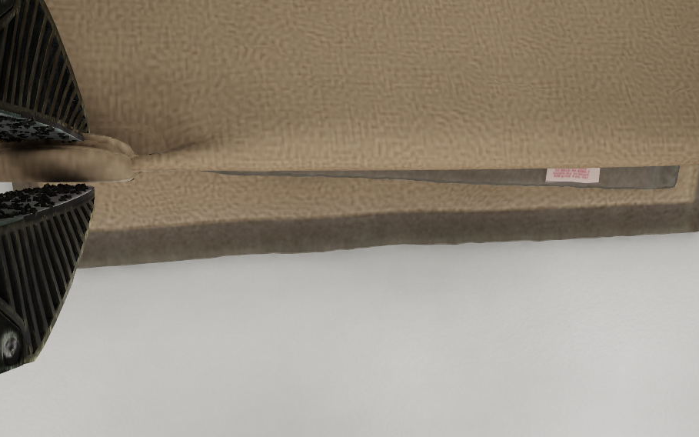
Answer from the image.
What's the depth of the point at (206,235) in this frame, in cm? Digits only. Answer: 37.7
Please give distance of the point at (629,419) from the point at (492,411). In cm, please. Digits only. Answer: 8.3
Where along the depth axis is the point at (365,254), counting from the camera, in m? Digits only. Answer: 0.401
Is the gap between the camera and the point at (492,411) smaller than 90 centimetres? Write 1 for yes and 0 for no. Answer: 1
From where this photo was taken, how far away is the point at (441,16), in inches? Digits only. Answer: 9.5
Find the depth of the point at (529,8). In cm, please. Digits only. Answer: 25.0
